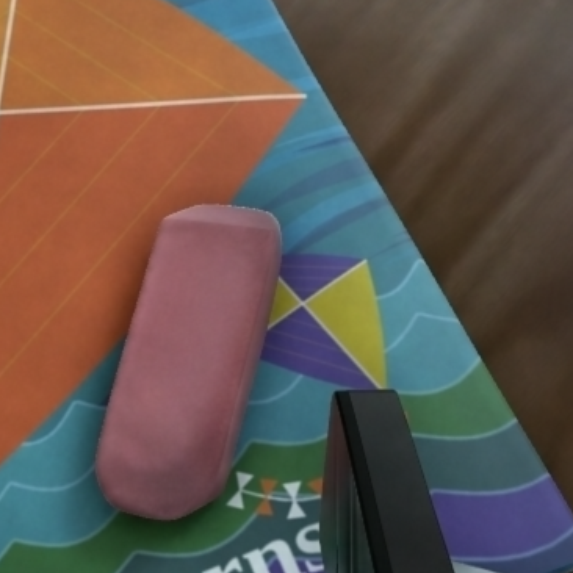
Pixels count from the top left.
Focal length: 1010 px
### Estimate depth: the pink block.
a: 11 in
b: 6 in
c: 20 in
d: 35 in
b

